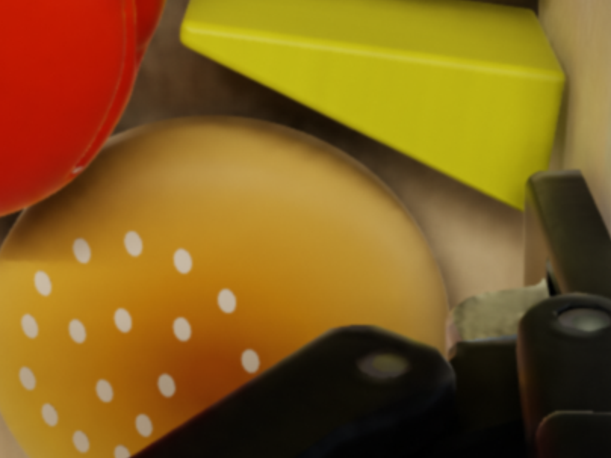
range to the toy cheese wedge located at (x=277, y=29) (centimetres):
17
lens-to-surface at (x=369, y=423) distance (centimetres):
11
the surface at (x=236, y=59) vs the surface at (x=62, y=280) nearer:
surface at (x=236, y=59)
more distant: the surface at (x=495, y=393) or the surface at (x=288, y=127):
surface at (x=288, y=127)
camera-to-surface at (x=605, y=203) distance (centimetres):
15
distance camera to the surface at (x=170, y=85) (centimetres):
20
